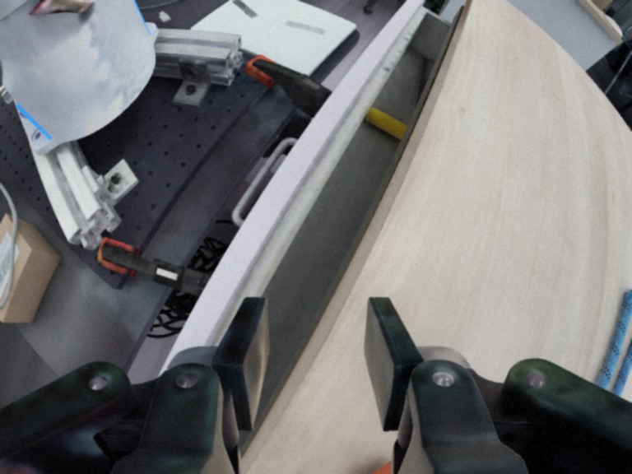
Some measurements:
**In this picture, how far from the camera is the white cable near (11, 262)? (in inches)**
6.8 inches

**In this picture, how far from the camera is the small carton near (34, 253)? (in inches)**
7.4 inches

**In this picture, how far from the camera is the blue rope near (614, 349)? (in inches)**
6.1 inches

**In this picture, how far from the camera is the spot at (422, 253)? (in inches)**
5.9 inches

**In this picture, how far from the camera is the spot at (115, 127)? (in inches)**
10.2 inches

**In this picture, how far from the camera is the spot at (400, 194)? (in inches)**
6.1 inches

